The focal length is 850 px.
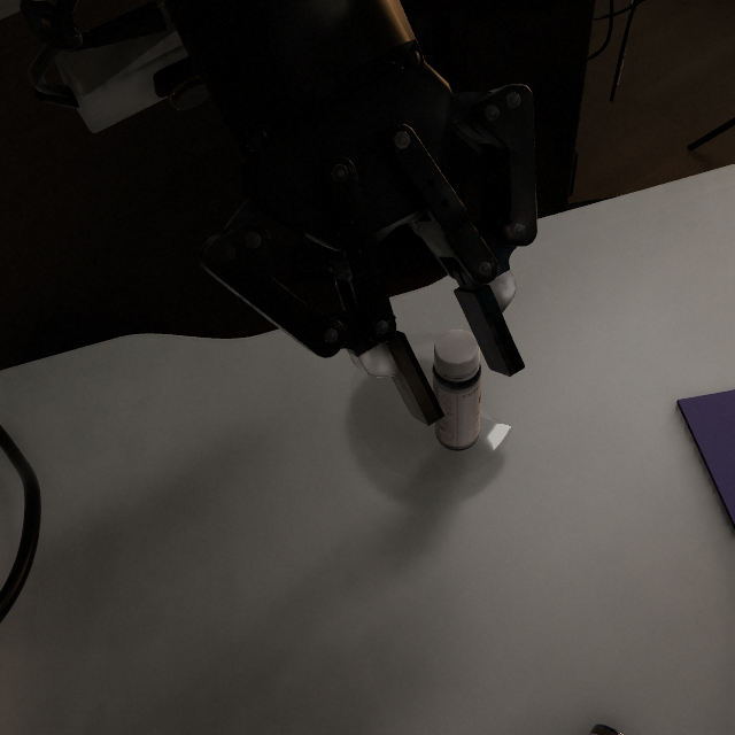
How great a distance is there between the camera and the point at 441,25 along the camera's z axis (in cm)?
114.8

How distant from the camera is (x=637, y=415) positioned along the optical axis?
47.3 centimetres

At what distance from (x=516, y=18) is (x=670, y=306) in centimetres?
34.4

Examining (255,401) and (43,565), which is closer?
(43,565)

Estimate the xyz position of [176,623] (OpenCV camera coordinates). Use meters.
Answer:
(-0.096, 0.128, 0.426)

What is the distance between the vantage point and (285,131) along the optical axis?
29.3 centimetres

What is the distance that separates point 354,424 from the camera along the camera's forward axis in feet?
1.594

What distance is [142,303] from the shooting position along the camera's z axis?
155.9 cm

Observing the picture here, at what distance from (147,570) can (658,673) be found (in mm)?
256

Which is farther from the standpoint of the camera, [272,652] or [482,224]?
[272,652]

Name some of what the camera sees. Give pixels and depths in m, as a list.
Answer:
- small bottle (450, 399): 0.412 m
- black power cable (16, 572): 0.348 m

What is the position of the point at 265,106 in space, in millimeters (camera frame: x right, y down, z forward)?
(-33, -85, 276)

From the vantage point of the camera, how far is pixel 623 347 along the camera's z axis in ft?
1.642

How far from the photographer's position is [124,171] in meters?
1.781

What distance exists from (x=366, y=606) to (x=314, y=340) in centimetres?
17.5

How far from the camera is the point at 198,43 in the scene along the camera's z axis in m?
0.279

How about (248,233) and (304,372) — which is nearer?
(248,233)

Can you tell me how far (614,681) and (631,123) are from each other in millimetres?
1542
